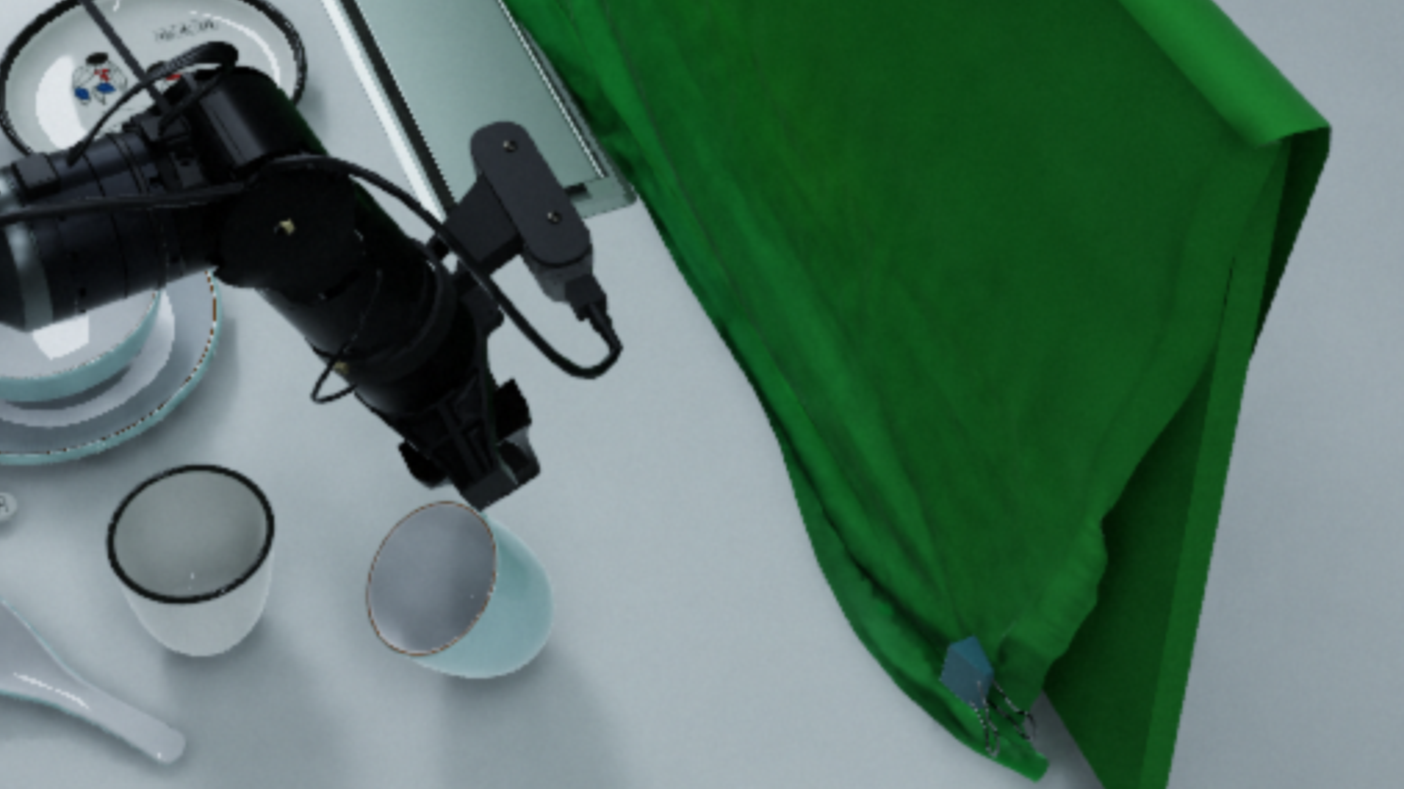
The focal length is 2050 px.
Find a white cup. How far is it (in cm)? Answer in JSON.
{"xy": [220, 530], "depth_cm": 99.0}
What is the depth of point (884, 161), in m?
0.925
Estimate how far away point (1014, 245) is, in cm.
83.0
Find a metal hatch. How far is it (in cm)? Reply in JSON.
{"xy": [444, 1], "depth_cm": 132.4}
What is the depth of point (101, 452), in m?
1.064
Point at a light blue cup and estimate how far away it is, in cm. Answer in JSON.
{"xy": [474, 577], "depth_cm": 99.1}
